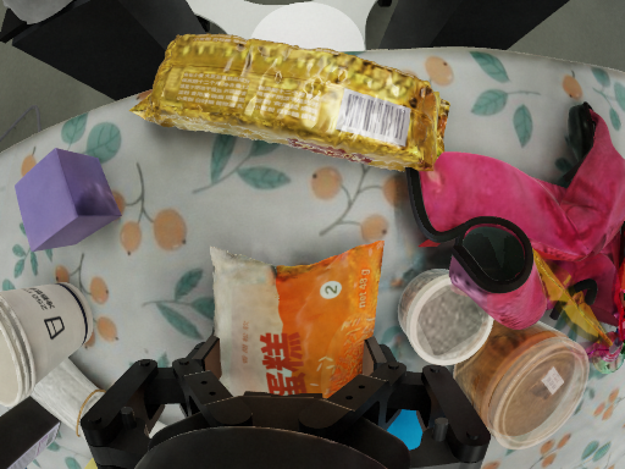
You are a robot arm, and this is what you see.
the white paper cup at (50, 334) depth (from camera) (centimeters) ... 15
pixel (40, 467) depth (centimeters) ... 23
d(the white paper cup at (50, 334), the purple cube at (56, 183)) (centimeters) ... 10
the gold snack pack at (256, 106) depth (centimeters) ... 15
